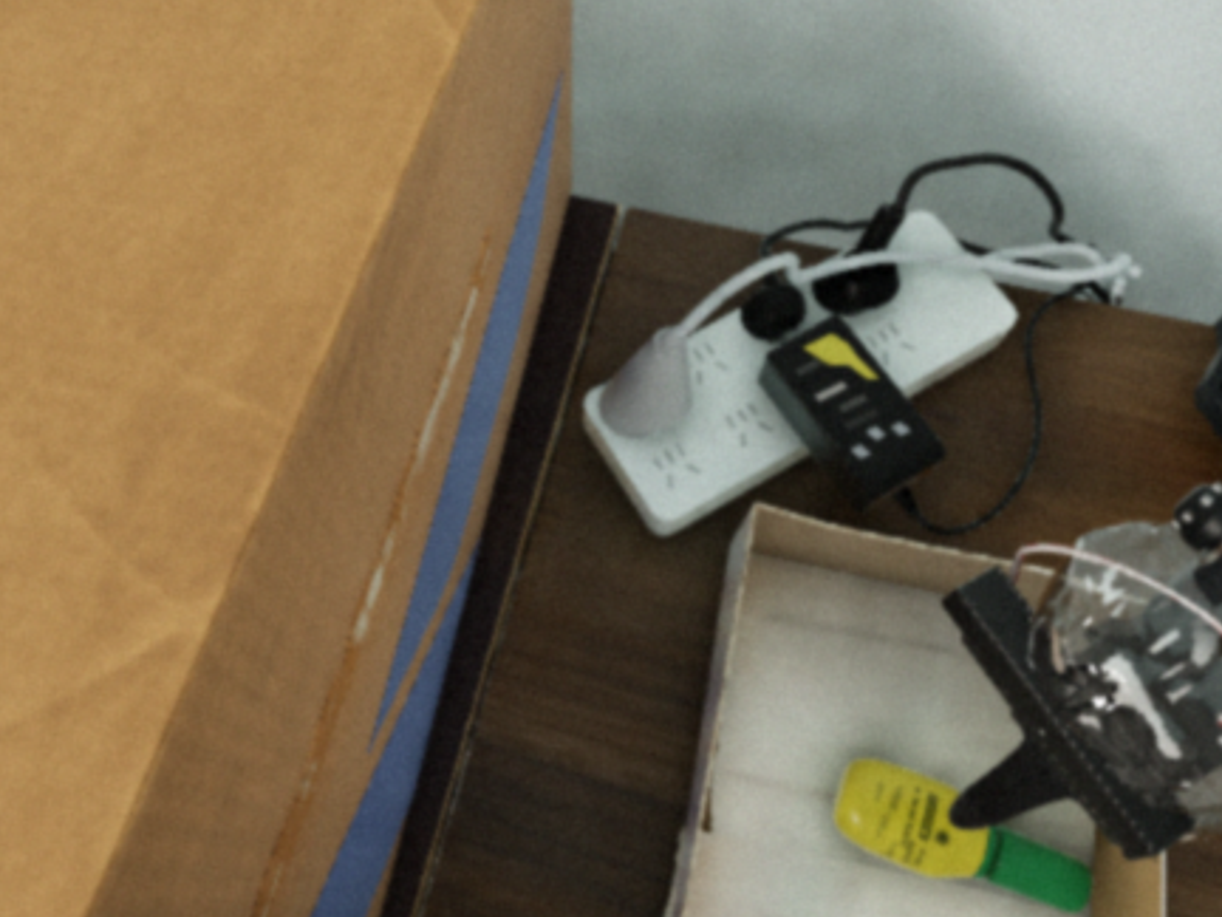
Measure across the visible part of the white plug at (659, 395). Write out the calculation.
Actual size ≈ 3.7 cm
Edges: (626, 362), (682, 418)
Size in pixels = √((682 - 626)² + (418 - 362)²) = 79 px
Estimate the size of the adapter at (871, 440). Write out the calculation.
Actual size ≈ 9.1 cm
Edges: (793, 336), (916, 501)
Size in pixels = √((916 - 793)² + (501 - 336)²) = 206 px
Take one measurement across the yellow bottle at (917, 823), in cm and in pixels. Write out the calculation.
Actual size ≈ 3.8 cm
Edges: (901, 865), (936, 778)
Size in pixels = √((936 - 901)² + (865 - 778)²) = 94 px
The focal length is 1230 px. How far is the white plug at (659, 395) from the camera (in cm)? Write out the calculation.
Depth = focal length × actual size / size in pixels = 1230 × 3.7 / 79 = 57.6 cm
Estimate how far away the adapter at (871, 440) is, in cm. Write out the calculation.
Depth = focal length × actual size / size in pixels = 1230 × 9.1 / 206 = 54.3 cm
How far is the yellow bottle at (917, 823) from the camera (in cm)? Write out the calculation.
Depth = focal length × actual size / size in pixels = 1230 × 3.8 / 94 = 49.7 cm
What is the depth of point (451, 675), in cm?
57.6
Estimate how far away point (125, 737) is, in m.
0.226
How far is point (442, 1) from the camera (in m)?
0.357
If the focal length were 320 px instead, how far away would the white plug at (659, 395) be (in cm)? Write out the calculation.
Depth = focal length × actual size / size in pixels = 320 × 3.7 / 79 = 15.0 cm
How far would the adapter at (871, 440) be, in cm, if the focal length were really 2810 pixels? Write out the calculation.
Depth = focal length × actual size / size in pixels = 2810 × 9.1 / 206 = 124.1 cm
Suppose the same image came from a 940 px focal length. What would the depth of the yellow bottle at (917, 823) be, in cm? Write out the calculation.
Depth = focal length × actual size / size in pixels = 940 × 3.8 / 94 = 38.0 cm
